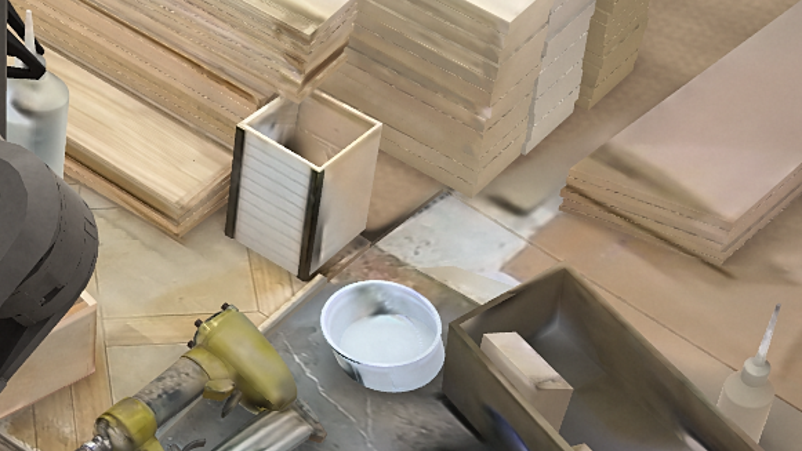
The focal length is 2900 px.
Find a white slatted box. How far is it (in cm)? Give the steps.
Location: (298, 192)
Edges: (285, 270), (315, 89)
Apparent size = sqrt((315 - 285)^2 + (270 - 89)^2) = 183 px
Real size ≈ 18.7 cm
Depth = focal length * real size / apparent size = 2900 * 18.7 / 183 = 296.3 cm
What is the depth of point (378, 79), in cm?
305.0
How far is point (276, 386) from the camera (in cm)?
280.1
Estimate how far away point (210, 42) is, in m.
2.966
